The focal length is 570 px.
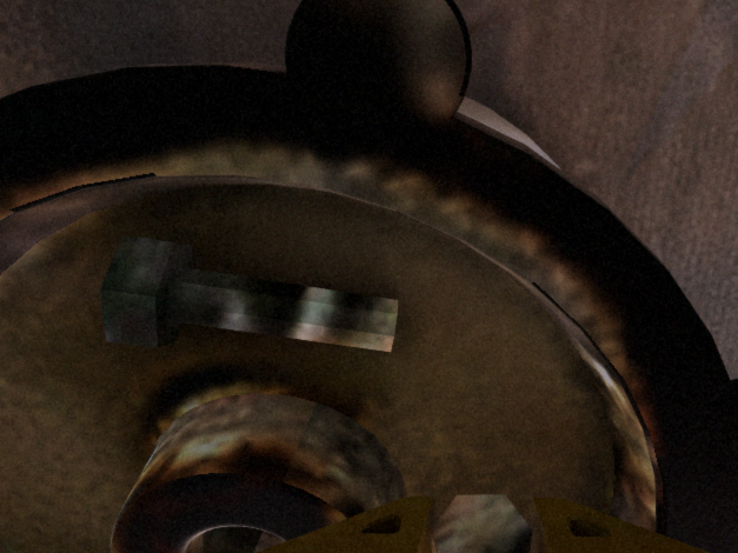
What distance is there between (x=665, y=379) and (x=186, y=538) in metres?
0.089

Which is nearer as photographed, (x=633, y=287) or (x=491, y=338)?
(x=633, y=287)

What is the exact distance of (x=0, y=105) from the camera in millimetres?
89

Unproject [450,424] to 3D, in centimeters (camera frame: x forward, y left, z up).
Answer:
(11.4, -1.7, -3.0)

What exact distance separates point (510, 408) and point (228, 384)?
56 millimetres

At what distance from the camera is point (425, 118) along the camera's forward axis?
0.079 metres

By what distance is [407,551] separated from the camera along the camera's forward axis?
72 mm

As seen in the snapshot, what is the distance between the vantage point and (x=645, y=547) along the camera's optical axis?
0.222ft

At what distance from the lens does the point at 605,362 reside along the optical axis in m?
0.091

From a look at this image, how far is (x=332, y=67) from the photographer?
0.079m

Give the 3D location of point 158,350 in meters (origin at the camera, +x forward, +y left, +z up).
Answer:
(0.118, 0.040, -0.014)

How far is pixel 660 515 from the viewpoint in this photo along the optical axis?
0.325 ft

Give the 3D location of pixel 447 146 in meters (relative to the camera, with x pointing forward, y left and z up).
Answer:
(0.080, -0.011, 0.018)

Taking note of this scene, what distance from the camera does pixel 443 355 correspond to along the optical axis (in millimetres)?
109

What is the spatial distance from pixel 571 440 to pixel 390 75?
80 millimetres

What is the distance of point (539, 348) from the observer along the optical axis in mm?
106

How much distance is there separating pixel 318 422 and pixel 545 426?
4.5cm

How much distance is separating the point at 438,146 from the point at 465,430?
6.1cm

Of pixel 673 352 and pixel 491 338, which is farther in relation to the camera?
pixel 491 338

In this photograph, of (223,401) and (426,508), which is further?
(223,401)

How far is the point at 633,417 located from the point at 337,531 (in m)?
0.053
